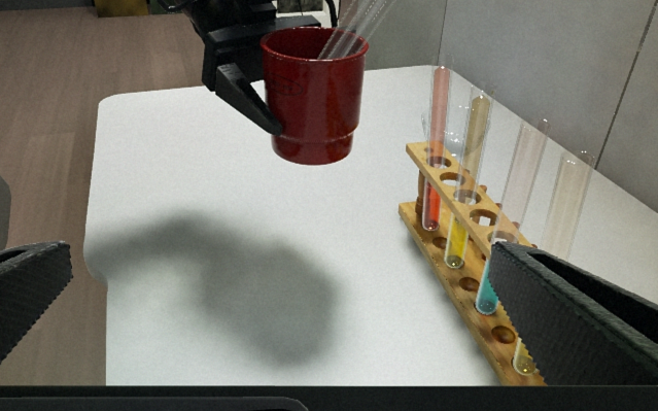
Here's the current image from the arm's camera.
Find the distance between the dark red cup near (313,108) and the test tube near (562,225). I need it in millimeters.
approximately 185mm
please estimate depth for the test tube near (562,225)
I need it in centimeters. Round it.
approximately 30cm
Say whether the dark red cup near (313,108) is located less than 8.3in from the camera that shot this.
nope
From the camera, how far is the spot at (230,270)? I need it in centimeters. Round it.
approximately 48cm
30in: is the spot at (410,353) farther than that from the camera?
nope
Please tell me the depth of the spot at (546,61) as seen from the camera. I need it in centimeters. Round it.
approximately 71cm
